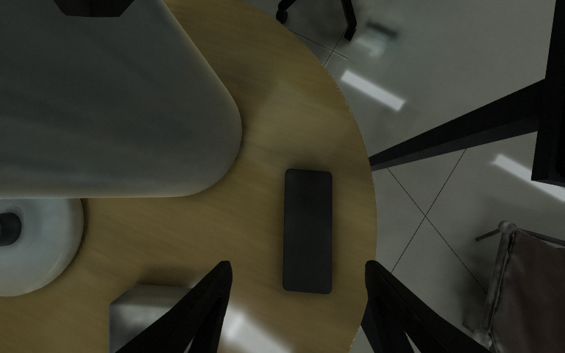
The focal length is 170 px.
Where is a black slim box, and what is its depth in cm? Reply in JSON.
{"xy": [301, 207], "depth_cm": 17.1}
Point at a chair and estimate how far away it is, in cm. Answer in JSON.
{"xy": [348, 3], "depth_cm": 82.0}
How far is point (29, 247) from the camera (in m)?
0.187
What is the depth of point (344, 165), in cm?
18.7
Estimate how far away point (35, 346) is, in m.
0.194
